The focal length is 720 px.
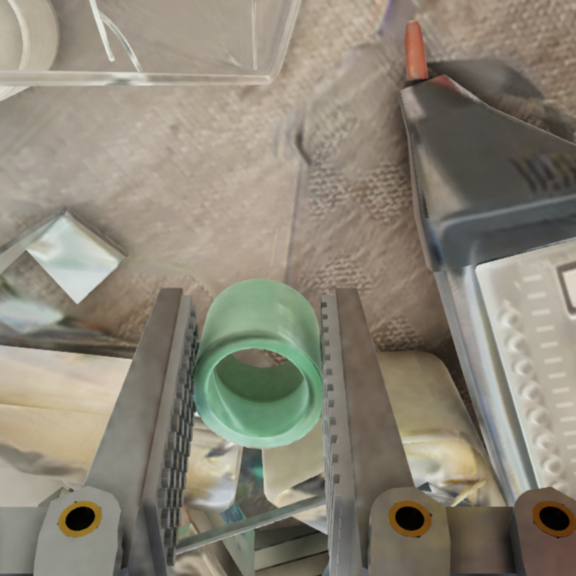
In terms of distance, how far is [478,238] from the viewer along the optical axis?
0.600 feet

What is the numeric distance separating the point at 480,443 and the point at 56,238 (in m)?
0.135

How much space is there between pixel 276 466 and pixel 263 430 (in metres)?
0.047

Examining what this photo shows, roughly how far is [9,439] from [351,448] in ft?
0.409

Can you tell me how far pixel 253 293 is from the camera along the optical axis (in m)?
0.164

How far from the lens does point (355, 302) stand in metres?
0.149

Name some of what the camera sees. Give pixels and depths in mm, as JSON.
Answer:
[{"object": "green pipe fitting", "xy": [281, 311], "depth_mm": 156}]

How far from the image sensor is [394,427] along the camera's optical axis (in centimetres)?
12.0

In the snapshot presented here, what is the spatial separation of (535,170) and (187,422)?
0.106 meters

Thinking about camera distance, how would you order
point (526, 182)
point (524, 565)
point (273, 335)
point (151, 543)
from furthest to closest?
point (526, 182), point (273, 335), point (151, 543), point (524, 565)

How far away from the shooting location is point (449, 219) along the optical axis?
18.3 cm

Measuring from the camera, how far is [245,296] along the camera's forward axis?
16.2 cm

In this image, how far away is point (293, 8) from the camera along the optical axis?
0.190 meters

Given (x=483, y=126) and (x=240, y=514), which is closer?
(x=483, y=126)

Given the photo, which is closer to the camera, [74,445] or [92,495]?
[92,495]

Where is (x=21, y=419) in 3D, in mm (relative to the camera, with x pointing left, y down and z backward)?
(74, 37, -200)

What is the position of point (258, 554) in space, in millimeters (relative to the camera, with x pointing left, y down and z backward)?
(11, 93, -252)

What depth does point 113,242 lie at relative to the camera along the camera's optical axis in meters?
0.218
